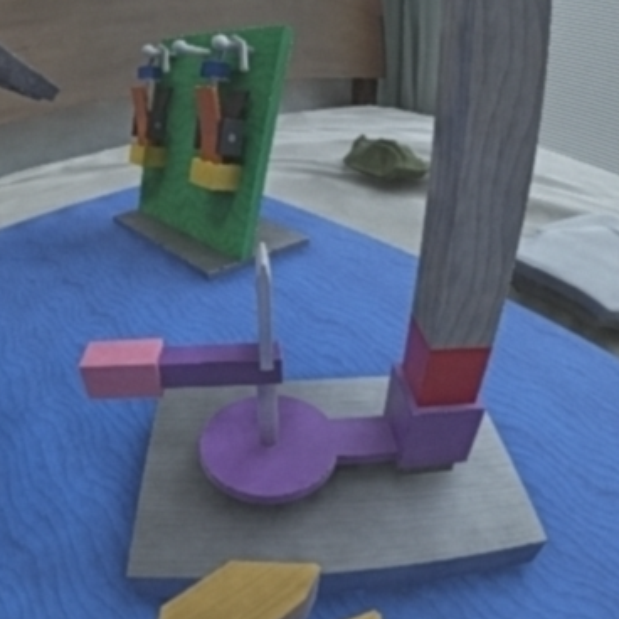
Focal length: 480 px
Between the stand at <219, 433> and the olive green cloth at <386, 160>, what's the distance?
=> 494 millimetres
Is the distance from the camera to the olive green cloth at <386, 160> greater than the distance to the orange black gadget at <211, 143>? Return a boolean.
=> true
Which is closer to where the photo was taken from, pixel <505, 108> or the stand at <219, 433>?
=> pixel <505, 108>
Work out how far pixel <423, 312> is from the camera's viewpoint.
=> 150 millimetres
